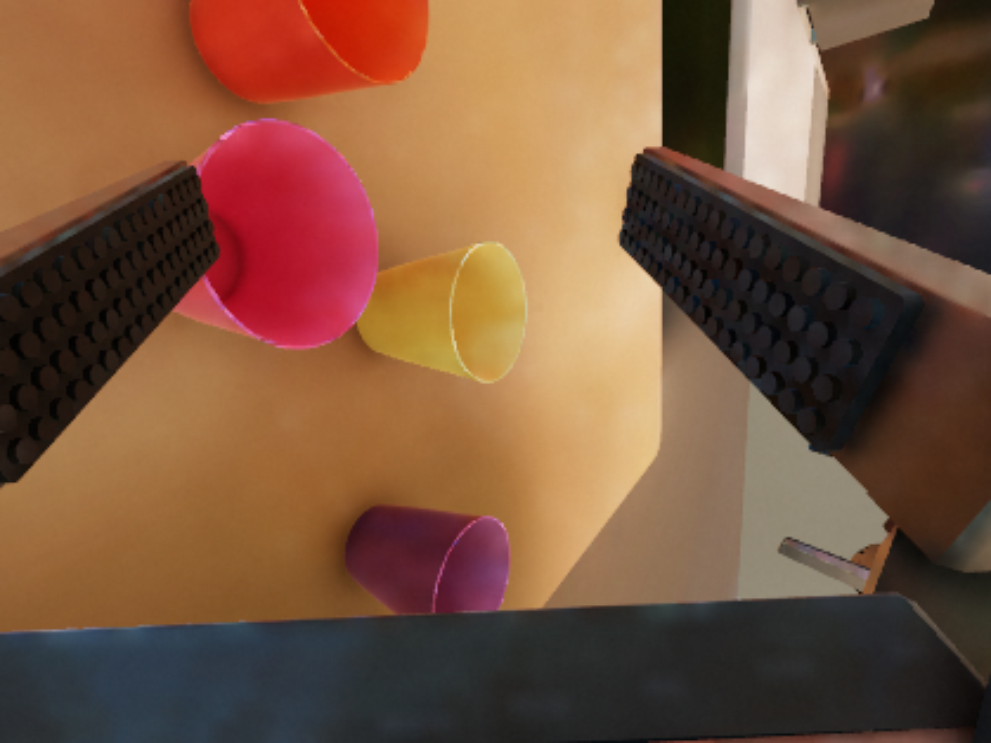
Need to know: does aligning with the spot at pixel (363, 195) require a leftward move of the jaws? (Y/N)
Y
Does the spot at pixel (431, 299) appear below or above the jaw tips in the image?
below
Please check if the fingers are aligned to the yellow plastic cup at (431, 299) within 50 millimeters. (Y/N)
N
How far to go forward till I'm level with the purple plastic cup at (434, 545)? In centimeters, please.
approx. 4.3 centimeters
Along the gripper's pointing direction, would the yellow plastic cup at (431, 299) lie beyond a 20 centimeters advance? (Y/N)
N
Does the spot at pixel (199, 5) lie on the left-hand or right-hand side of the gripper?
left
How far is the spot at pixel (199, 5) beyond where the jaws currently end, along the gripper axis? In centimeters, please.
approx. 13.2 centimeters
